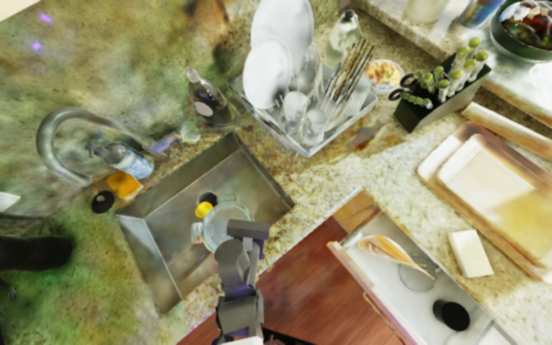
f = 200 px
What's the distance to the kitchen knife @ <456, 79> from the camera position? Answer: approximately 45.3 centimetres
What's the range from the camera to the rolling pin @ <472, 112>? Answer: approximately 67.9 centimetres
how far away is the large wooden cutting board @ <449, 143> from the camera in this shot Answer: approximately 67.5 centimetres
